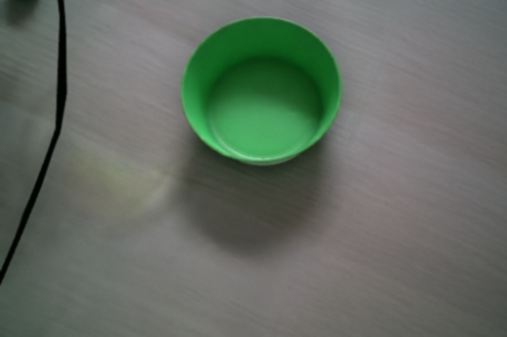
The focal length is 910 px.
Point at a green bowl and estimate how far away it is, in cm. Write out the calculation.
Position in the image: (292, 91)
Endpoints: (206, 144), (315, 35)
Size in pixels = √((315 - 206)² + (144 - 35)²) = 154 px
Actual size ≈ 11.2 cm
Distance from the camera = focal length × actual size / size in pixels = 910 × 11.2 / 154 = 66.2 cm
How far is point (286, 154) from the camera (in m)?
0.667
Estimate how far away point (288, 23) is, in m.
0.664
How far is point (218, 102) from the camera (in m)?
0.682
